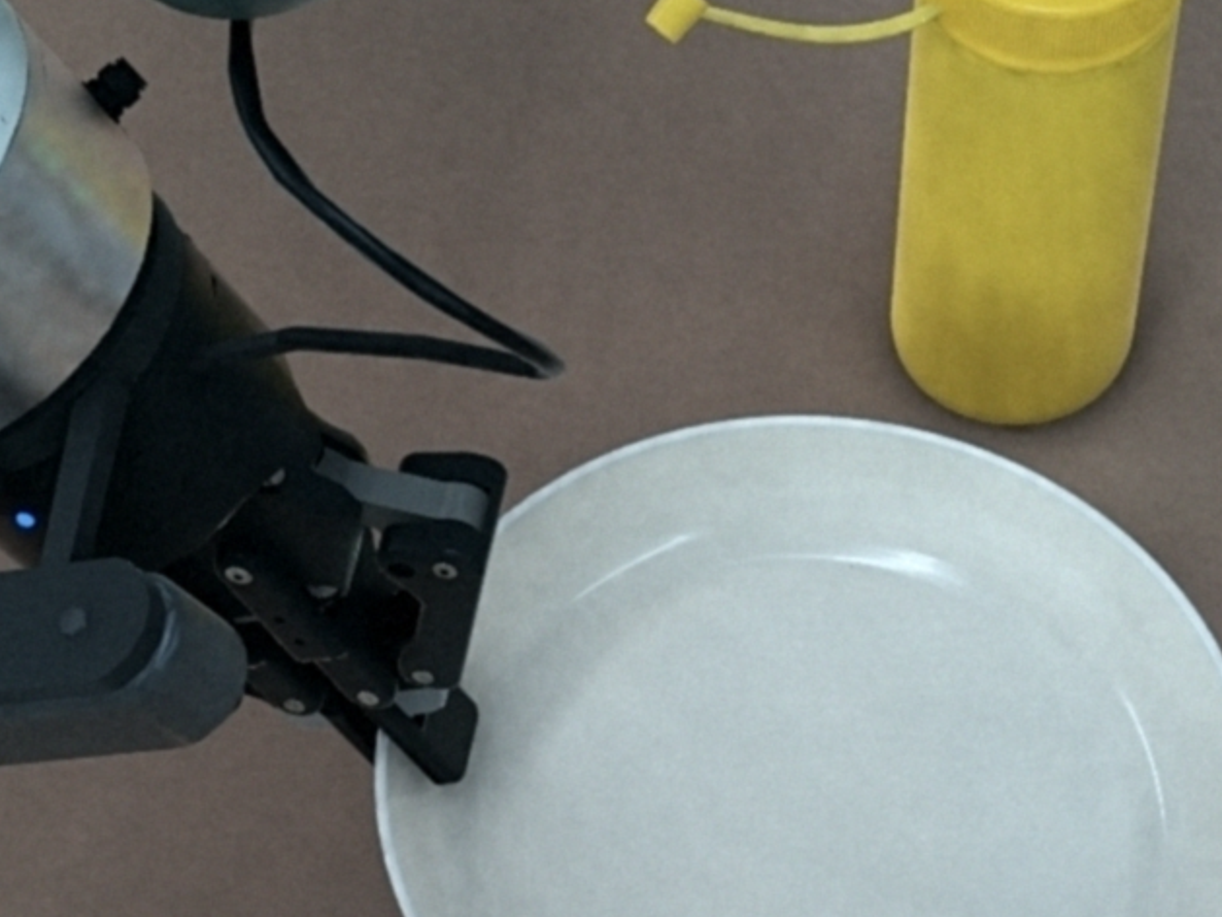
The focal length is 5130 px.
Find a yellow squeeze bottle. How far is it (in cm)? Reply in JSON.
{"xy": [976, 290], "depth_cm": 125.0}
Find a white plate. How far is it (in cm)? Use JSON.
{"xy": [1020, 807], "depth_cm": 117.8}
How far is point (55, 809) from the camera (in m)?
1.26
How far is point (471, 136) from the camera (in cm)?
135.5
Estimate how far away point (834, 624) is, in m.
1.20
